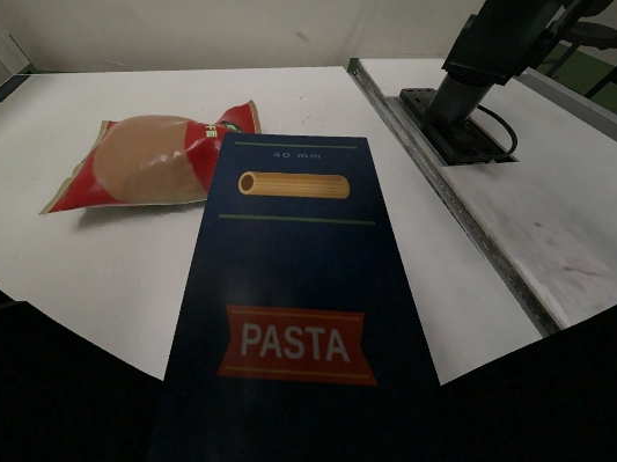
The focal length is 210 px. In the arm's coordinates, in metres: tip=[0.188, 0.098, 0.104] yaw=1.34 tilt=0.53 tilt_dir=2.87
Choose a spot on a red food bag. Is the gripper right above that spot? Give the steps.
Red food bag: at (118, 162)
Spot straight below the gripper: (284, 377)
Gap right in the picture ~ -0.172 m
Gap up in the picture ~ 0.181 m
Picture right, in the arm's axes = (cos(yaw), sin(yaw)) = (cos(1.34), sin(1.34)) = (0.229, 0.973)
Picture up, in the arm's axes = (-sin(yaw), cos(yaw)) = (-0.973, 0.229)
Move = gap right * picture right + gap up * picture up = -0.172 * (0.229, 0.973) + 0.181 * (-0.973, 0.229) = (-0.216, -0.126) m
Goal = tip + move = (0.188, 0.098) + (-0.216, -0.126) = (-0.028, -0.028) m
Length of the move = sqrt((-0.216)**2 + (-0.126)**2) = 0.250 m
Lined up (within 0.02 m)? 0.250 >= 0.02, so no
